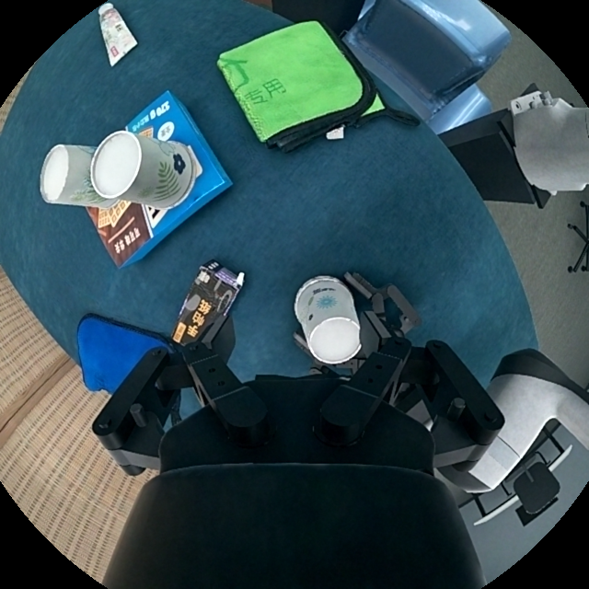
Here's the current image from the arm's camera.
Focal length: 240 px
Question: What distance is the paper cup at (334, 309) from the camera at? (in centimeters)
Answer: about 21.2 centimeters

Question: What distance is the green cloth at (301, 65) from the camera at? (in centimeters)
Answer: about 17.5 centimeters

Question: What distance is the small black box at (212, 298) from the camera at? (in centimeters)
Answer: about 25.7 centimeters

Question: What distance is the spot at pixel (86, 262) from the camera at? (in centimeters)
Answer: about 27.1 centimeters

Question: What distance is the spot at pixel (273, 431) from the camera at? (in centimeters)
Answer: about 6.0 centimeters

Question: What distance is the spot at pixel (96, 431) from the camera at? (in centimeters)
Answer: about 4.9 centimeters

